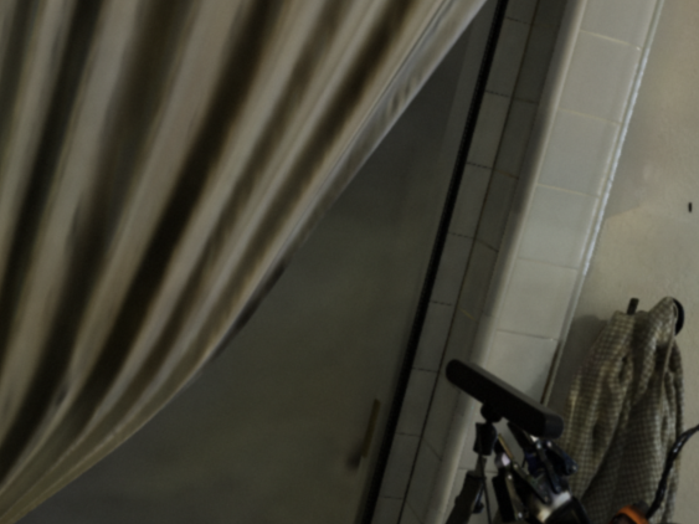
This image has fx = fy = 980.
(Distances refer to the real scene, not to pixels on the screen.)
The spot at pixel [425, 473] and the spot at pixel [170, 191] sit about 63.0 cm from each other.
The camera sees the spot at pixel [175, 405] at a depth of 141.6 cm.
Between the spot at pixel [108, 381] and the spot at pixel [668, 510], the one more in the foreground is the spot at pixel [108, 381].
As the crow flies, the spot at pixel [13, 406] to the spot at pixel [175, 405] is 30.7 cm.
The spot at pixel [13, 406] has a depth from the camera of 114.6 cm.
Relative to the camera, the spot at pixel [425, 473] sits at a depth of 150.3 cm.
